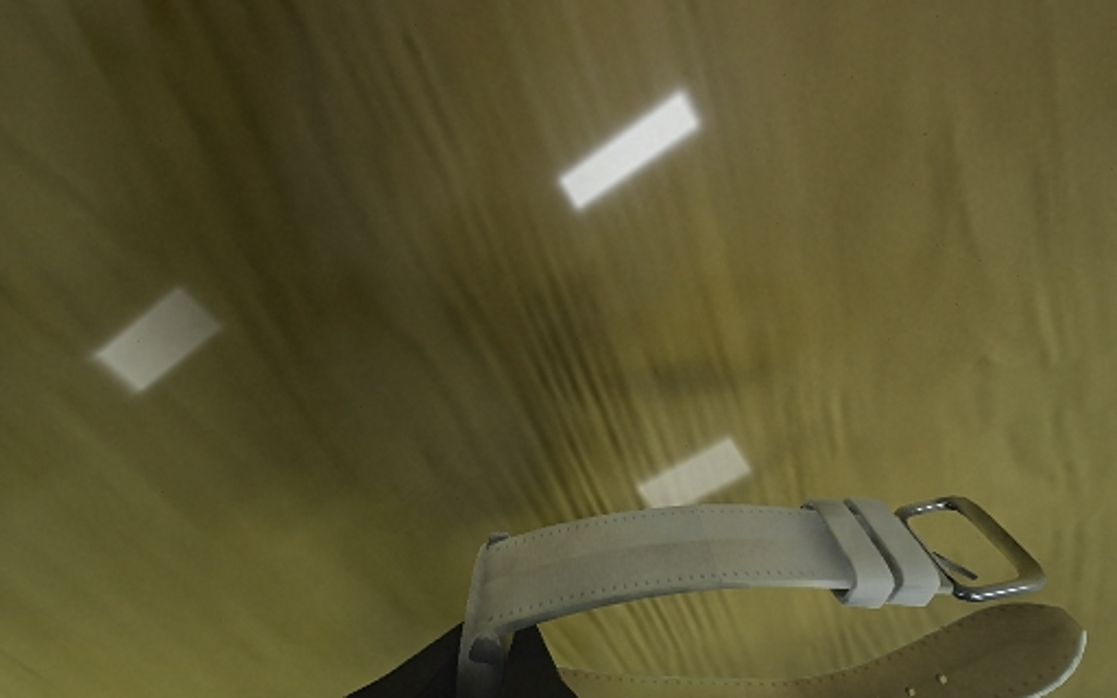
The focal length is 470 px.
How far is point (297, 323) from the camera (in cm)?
12.3
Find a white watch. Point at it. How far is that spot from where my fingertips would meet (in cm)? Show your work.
Where the fingertips would meet: at (500, 649), depth ≈ 9.3 cm
White watch: at (808, 535), depth ≈ 7.3 cm
Forward = object depth - fingertip depth = 7.3 - 9.3 = -2.0 cm
Right of the fingertips ≈ 5.1 cm
Down from the fingertips ≈ -3.1 cm
Distance = sqrt(forward^2 + right^2 + down^2) = sqrt((-2.0)^2 + 5.1^2 + (-3.1)^2) = 6.3 cm
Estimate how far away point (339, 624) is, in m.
0.17
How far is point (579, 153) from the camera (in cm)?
10.8
